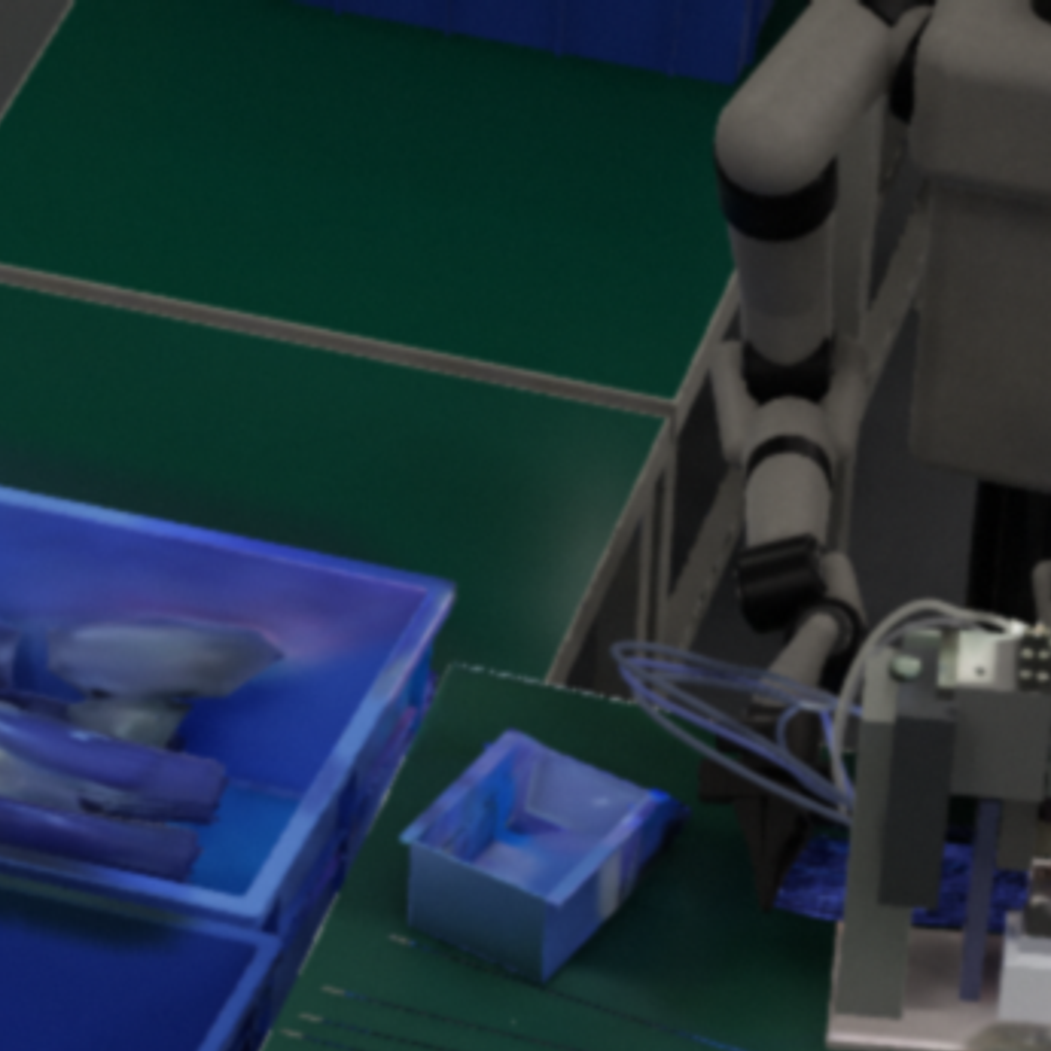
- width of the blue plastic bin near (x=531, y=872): 0.16 meters
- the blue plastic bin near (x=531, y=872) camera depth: 4.58 meters
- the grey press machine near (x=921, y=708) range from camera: 4.26 meters
